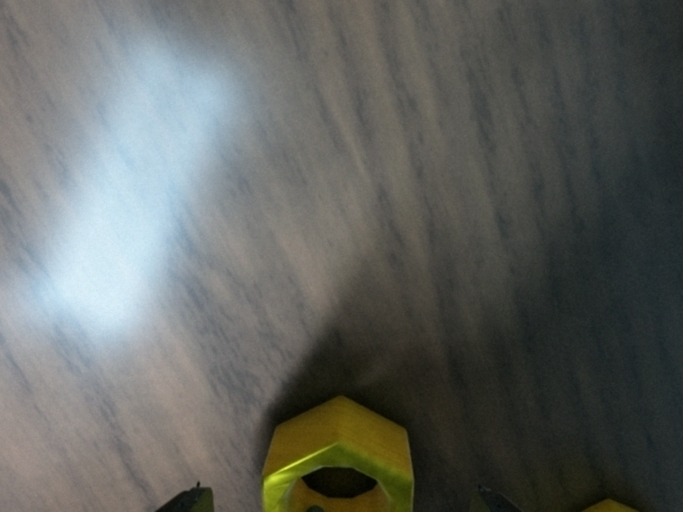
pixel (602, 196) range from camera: 8.5 cm
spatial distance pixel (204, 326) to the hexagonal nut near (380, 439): 4.4 cm
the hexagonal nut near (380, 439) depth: 9.1 cm
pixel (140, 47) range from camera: 8.2 cm
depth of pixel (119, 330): 9.8 cm
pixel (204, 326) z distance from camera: 9.6 cm
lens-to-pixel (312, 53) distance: 8.1 cm
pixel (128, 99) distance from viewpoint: 8.4 cm
